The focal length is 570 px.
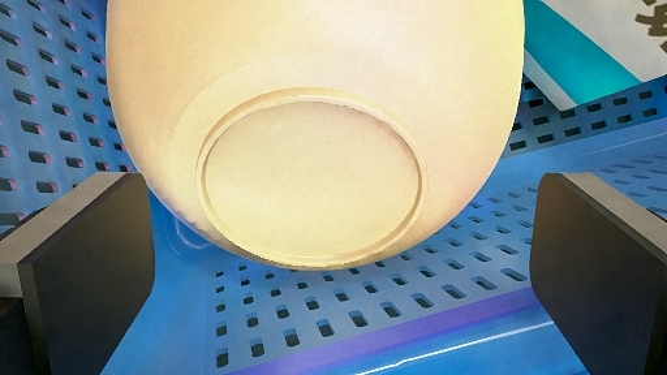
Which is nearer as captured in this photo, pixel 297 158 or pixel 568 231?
pixel 568 231

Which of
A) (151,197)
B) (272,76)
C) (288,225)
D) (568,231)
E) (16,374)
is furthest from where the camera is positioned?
(151,197)

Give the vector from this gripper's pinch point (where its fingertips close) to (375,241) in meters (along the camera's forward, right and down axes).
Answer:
(0.041, 0.009, 0.006)

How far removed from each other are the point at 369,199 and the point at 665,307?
7.4 cm

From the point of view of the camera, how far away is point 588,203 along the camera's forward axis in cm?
7.8

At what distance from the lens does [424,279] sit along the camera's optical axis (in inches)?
5.61

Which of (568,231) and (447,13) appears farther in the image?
(447,13)

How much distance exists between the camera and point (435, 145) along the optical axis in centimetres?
12.2

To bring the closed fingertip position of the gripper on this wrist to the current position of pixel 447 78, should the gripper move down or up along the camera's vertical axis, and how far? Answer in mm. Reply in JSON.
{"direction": "up", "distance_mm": 29}

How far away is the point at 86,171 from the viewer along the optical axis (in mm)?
157

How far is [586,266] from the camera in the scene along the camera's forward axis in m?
0.079

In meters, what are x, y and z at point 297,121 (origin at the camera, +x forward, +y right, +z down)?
(0.116, -0.007, -0.013)

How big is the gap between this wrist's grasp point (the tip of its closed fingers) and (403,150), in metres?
0.029

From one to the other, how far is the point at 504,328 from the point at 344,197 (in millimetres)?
44

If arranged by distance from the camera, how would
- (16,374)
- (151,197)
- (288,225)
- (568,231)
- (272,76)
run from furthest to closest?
(151,197)
(288,225)
(272,76)
(568,231)
(16,374)

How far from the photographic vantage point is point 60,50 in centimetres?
16.0

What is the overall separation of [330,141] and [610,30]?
0.353ft

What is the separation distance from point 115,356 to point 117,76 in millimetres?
63

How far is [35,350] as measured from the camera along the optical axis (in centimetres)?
6.4

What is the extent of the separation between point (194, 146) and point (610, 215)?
0.082 metres

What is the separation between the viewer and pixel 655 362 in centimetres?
6.4

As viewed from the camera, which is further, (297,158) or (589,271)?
(297,158)

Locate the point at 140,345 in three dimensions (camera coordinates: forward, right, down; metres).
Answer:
(0.136, -0.046, 0.037)

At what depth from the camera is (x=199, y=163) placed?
0.121 metres

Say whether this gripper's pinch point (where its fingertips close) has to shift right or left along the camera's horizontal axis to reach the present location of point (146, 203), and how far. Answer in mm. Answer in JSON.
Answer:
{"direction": "left", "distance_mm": 33}

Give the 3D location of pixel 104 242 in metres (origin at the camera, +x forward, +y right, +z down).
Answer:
(0.080, -0.032, 0.008)

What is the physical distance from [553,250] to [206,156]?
7.0 centimetres
